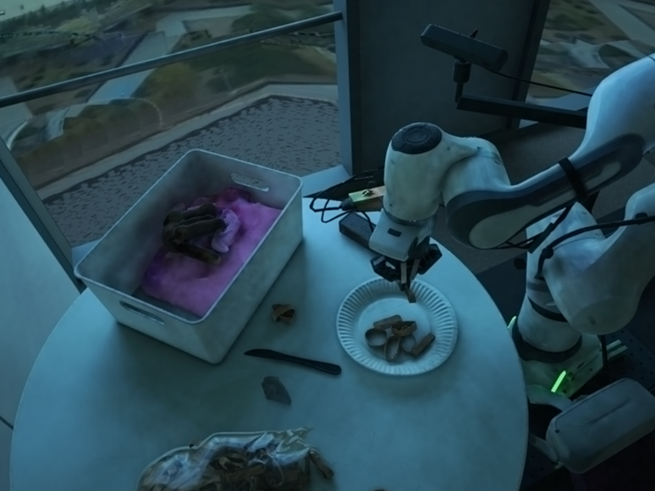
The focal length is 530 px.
What's the camera depth reading for the dark brown plush located at [177, 233]?
1.01m
does the white rounded box located at [604, 446] sit closer to the lens than the plastic basket located at [110, 256] does
Yes
Which is farther from the spot the photo was taken from, the spot at [356, 90] or the black plastic knife located at [323, 367]?
The spot at [356, 90]
If I'm looking through this camera, how far away is the spot at [636, 287]?
0.77m
I'd like the distance from the camera to the spot at [425, 5].
2.31m
Please report how much more distance separates the camera from the spot at [546, 413] than from the spot at [604, 407].
0.22m
Which lies at the greater depth: the spot at [229, 291] or the spot at [76, 304]?
The spot at [76, 304]
How far is it from the black plastic knife located at [323, 367] over to the plastic basket located at [110, 256]?
0.46m
